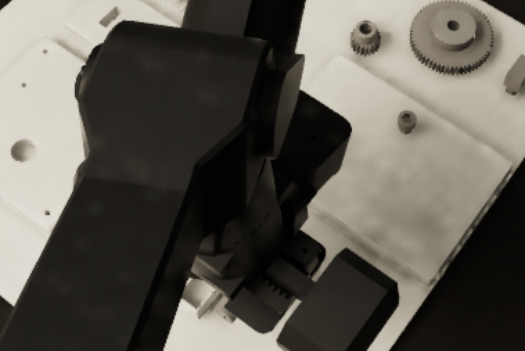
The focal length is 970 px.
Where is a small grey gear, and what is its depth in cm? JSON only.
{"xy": [367, 40], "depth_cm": 71.0}
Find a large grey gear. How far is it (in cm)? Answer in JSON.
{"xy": [445, 22], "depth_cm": 71.5}
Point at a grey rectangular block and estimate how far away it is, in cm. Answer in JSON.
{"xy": [518, 75], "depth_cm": 68.8}
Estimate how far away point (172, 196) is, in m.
0.317
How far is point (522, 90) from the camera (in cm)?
71.2
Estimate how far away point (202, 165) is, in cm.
32.9
